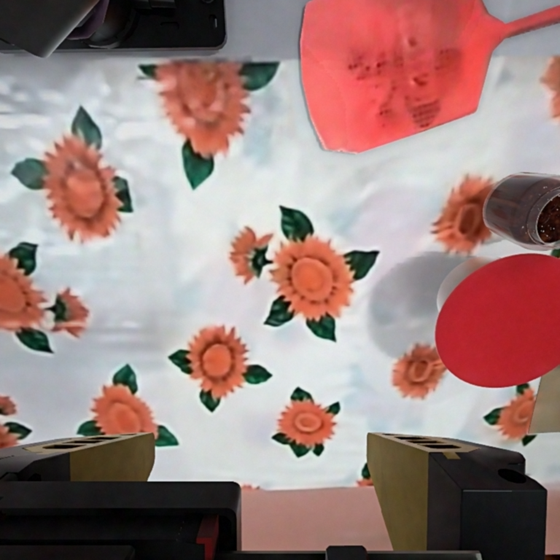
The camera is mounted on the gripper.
distance camera to point [478, 33] (mm): 291
depth of the red-lidded tub near [503, 313] (mm): 305
3D distance between point [399, 524] and the red-lidded tub near [503, 313] (mm): 252
depth to point [558, 284] (mm): 295
point [399, 524] observed depth (mm): 116
point [171, 43] depth from viewpoint (mm): 282
